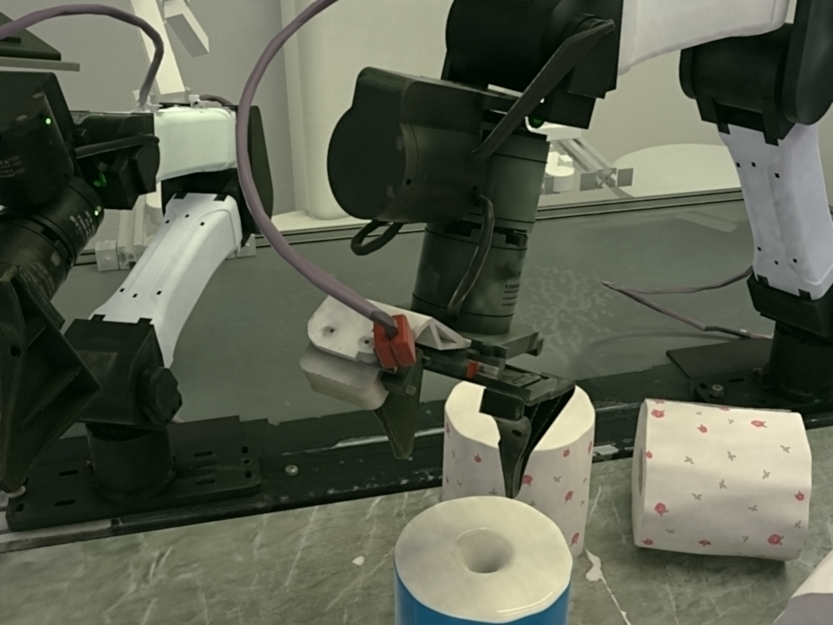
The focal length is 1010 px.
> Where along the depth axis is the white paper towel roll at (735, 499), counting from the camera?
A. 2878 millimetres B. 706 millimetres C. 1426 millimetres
B
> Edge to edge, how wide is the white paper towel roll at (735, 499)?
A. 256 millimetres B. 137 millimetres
B
